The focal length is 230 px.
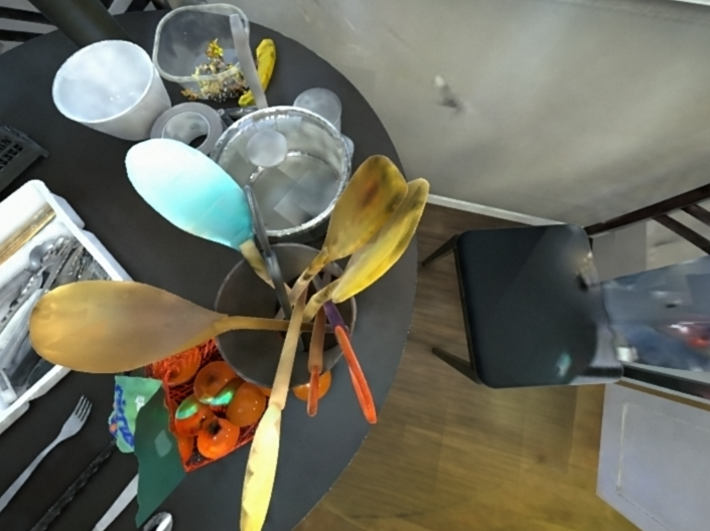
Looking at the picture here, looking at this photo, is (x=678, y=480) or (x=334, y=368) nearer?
(x=334, y=368)

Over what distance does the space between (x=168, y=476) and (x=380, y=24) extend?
827 millimetres

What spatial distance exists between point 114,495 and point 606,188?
4.753 ft

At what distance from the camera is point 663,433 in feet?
2.439

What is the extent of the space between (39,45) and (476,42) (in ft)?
3.097

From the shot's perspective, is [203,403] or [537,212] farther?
[537,212]

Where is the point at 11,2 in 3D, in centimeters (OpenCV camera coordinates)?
(-103.1, -79.2, 67.4)

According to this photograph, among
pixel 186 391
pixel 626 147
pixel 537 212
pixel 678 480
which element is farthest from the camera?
pixel 537 212

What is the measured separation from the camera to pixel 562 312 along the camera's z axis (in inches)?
24.63

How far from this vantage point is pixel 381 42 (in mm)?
542

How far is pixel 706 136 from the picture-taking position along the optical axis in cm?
56.9

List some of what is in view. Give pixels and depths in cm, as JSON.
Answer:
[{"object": "long yellow utensil", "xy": [267, 447], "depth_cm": 15.2}, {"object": "chair", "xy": [531, 298], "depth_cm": 63.4}, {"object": "blue spoon", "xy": [194, 179], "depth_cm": 14.2}]

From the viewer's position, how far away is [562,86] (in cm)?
54.0

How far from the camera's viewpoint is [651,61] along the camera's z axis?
45.9 cm

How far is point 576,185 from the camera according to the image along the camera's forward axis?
0.834m

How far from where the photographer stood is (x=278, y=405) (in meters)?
0.180

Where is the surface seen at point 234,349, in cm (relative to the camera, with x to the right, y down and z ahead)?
(-11.8, 8.2, 22.7)

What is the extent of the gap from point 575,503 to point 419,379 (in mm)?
741
